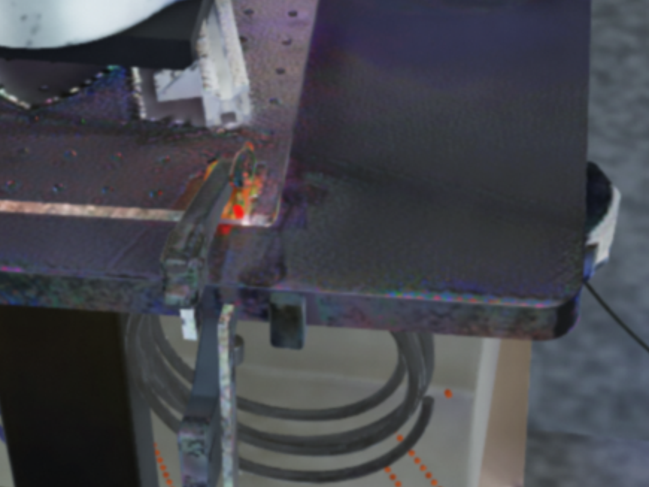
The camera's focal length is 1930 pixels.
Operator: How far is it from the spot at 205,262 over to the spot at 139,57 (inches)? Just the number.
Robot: 6.3
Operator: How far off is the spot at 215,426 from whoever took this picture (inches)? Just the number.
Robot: 38.4
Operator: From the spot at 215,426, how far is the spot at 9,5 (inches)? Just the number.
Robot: 9.4
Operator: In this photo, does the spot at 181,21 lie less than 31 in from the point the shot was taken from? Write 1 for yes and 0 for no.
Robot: 0
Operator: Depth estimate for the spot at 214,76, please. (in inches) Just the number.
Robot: 39.3
